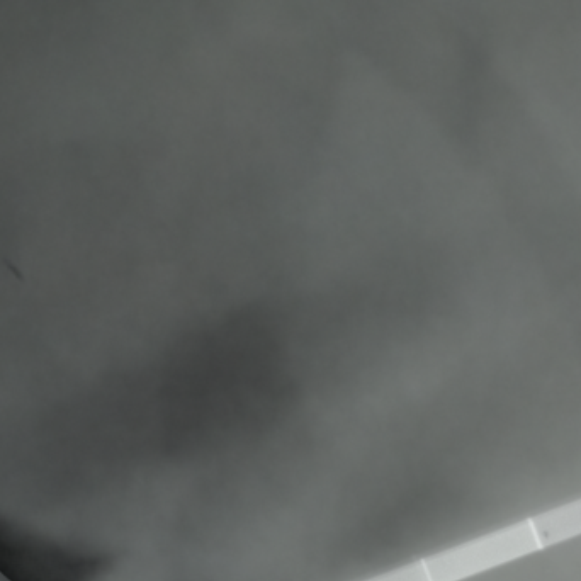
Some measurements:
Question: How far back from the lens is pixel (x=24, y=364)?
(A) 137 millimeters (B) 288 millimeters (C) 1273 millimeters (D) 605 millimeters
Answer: A

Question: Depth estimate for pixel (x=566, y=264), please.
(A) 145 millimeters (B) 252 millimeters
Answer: A

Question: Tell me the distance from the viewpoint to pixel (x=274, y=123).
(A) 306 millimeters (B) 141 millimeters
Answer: B

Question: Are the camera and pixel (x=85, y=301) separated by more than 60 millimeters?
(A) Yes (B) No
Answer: A

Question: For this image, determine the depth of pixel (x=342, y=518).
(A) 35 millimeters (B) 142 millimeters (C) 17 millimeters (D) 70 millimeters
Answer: B

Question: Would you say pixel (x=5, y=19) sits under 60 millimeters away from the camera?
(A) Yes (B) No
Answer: B

